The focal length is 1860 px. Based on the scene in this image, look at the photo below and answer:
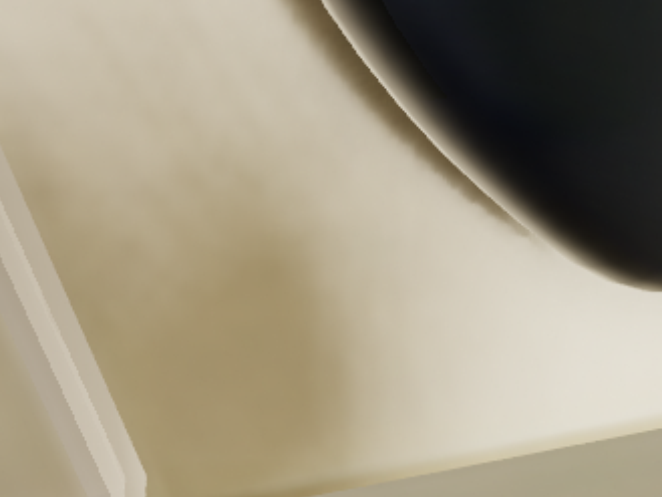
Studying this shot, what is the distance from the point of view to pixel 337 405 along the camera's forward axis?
0.758 ft

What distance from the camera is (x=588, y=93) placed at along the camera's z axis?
0.17 metres

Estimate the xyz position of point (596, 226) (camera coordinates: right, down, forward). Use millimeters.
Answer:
(27, -2, 187)

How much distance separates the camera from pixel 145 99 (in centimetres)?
20.4

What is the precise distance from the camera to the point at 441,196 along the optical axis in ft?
0.70

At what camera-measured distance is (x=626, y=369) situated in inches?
9.02

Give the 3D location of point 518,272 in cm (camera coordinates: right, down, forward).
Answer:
(2.2, 0.3, 22.0)

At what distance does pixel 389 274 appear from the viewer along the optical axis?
8.64 inches

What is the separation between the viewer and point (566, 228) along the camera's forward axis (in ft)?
0.62

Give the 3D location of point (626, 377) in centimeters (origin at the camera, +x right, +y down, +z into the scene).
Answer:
(3.6, 1.6, 23.0)

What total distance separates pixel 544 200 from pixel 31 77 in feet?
0.19

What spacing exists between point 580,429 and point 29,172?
0.252ft

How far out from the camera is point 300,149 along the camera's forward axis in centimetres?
20.9

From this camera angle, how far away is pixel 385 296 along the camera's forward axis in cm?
22.1
